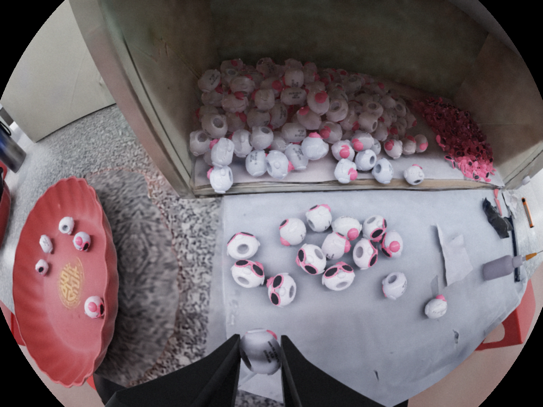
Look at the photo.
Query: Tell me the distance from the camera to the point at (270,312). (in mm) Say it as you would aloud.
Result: one hundred fifty-three millimetres
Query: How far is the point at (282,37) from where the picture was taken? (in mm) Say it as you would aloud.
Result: two hundred forty-seven millimetres
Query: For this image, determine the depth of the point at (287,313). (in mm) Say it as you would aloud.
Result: one hundred fifty-two millimetres
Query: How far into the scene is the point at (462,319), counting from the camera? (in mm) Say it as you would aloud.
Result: one hundred thirty-one millimetres
